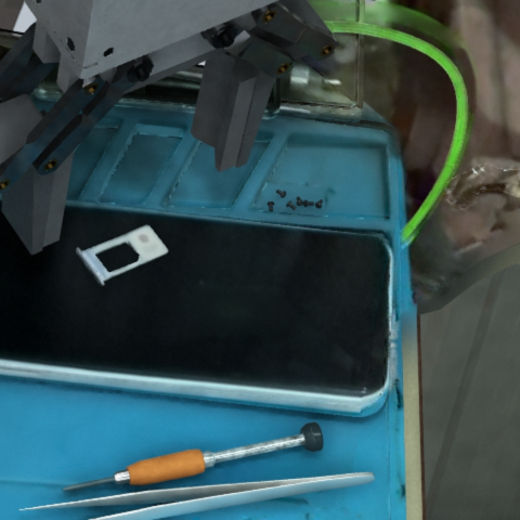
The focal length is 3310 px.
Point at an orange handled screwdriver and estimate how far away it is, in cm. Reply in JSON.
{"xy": [195, 466], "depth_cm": 120.8}
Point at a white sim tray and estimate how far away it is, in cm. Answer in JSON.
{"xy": [143, 247], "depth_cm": 126.2}
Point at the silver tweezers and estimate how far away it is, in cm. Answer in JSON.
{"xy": [206, 495], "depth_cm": 120.6}
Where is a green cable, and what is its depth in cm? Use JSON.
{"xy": [445, 64], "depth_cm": 132.5}
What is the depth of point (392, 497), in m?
1.213
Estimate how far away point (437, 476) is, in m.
2.186
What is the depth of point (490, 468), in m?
2.200
